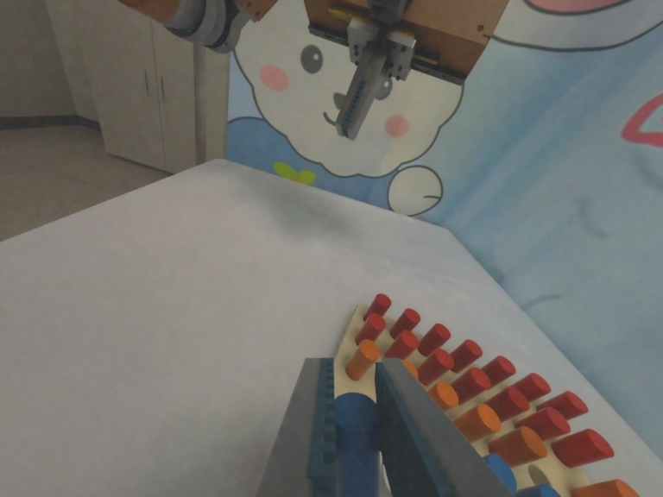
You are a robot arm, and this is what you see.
* **the orange peg at pixel (356, 365) → pixel (123, 261) length:** 21.2 centimetres
* **measured depth of pixel (145, 258):** 19.7 centimetres
* **the red peg at pixel (570, 456) z distance from camera:** 14.8 centimetres
